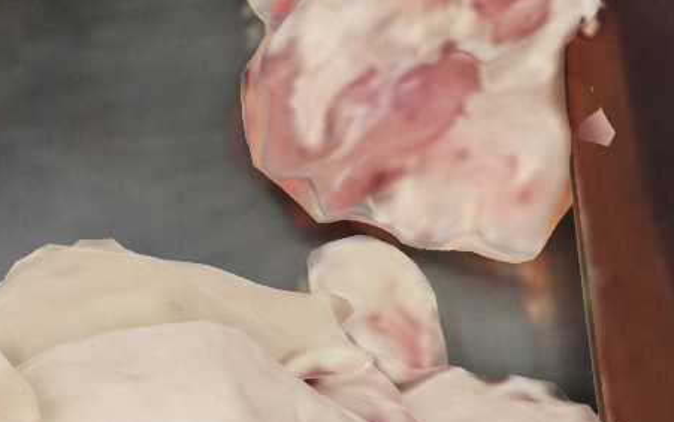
i need the depth for the surface at (165, 178)
Answer in millimetres. Return JSON.

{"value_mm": 519}

Camera-wise, the surface at (490, 340) or the surface at (76, 418), which is closer? Return JSON.

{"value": "surface at (76, 418)"}

What depth would a depth sensor at the camera report for the surface at (233, 111) (millimetres)? Return JSON.

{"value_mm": 529}

How far from the camera would you say the surface at (606, 325) is (millimetres)? Return JSON.

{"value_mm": 435}

What is the distance between the camera and the surface at (339, 183) (millimetres)? Return JSON.

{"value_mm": 486}

How far is the surface at (241, 415) from me, looking through this camera (millimetres)? Return JSON.

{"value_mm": 341}

The surface at (233, 111) from the surface at (490, 340), distance (millimetres)? Return JSON.

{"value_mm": 104}

